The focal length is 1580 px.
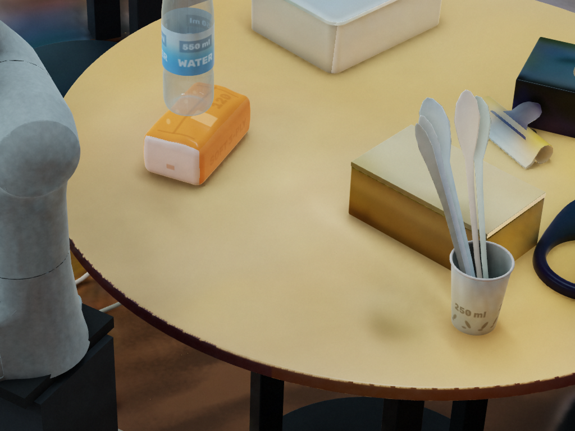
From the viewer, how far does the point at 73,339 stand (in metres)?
1.832

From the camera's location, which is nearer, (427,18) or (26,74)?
(26,74)

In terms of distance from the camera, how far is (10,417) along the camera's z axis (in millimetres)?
1849

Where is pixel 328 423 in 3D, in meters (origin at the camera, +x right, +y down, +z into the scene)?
(0.074, 0.377, 2.854)

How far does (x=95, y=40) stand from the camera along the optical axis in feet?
12.831

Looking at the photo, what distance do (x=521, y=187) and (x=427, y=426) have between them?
0.900 metres

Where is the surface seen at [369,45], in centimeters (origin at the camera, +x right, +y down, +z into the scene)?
(12.8, -26.6, 246.1)

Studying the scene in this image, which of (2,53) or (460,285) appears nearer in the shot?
(2,53)

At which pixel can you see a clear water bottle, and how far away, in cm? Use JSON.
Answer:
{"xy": [182, 32], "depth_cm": 198.3}

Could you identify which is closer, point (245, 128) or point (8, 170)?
point (8, 170)

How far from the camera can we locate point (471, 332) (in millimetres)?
1948

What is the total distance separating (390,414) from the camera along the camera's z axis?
2308 millimetres

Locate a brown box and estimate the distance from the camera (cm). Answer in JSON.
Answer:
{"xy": [383, 214], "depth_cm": 209.5}

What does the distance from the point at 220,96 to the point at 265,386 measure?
62.2 centimetres

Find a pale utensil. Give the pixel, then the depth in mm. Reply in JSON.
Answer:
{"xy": [439, 120], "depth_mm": 1934}

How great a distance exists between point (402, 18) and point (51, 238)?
0.936 metres

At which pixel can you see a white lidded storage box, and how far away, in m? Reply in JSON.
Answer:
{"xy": [292, 32], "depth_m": 2.462}

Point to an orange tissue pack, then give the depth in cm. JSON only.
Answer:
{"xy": [187, 141], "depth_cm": 215.3}

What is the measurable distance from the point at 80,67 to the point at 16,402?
209.7cm

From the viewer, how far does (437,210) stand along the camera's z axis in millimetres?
2019

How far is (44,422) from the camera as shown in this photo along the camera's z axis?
1.825 meters

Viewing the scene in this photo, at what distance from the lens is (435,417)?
2873 millimetres
